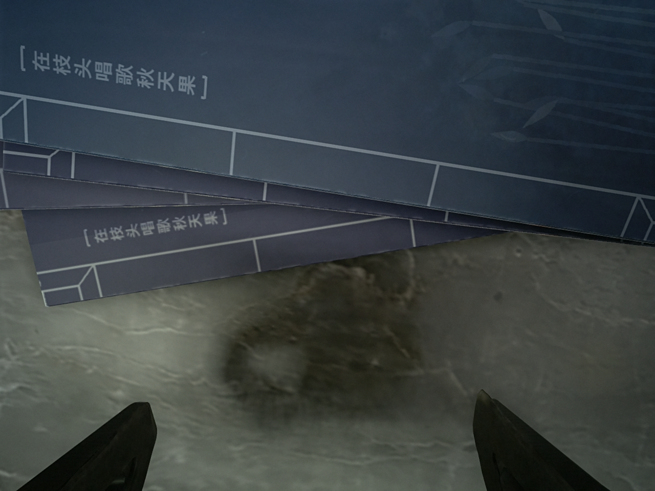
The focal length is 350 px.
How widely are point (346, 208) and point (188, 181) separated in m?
0.042

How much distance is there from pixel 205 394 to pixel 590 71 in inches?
5.55

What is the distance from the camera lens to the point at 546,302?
0.120 m

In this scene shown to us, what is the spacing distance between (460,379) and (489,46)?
0.101 meters

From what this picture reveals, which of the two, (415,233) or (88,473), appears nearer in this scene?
(88,473)

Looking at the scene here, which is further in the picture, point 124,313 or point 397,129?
point 124,313

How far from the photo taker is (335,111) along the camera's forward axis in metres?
0.081

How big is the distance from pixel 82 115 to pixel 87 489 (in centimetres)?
8.0

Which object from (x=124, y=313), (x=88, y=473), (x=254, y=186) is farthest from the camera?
(x=124, y=313)

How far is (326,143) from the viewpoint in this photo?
8.3 cm

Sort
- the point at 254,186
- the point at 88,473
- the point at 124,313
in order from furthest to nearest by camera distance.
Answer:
the point at 124,313, the point at 254,186, the point at 88,473

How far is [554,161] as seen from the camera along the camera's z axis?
83 mm

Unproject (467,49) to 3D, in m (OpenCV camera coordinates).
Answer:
(0.031, -0.043, 0.077)

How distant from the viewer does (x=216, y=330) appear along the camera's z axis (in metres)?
0.118

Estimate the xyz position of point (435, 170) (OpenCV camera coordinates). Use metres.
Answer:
(0.026, -0.018, 0.084)

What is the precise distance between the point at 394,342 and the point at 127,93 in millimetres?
105

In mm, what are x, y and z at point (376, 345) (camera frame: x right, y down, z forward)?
(17, 34, 119)

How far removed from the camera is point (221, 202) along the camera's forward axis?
0.327 feet

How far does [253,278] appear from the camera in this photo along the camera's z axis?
0.382 feet

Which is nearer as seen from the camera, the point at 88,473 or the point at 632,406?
the point at 88,473

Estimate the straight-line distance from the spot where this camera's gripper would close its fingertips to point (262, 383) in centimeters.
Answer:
3.2

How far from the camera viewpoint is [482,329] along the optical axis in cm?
12.0

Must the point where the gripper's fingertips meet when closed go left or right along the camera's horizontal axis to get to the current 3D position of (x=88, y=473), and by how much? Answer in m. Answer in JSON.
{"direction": "left", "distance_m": 0.043}

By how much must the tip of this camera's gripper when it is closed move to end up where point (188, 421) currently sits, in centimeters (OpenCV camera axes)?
(-4.5, 1.3, 2.6)

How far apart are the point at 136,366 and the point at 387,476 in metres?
0.095

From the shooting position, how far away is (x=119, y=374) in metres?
0.118

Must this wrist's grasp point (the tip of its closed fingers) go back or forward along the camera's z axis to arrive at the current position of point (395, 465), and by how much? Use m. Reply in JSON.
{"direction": "forward", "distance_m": 0.029}
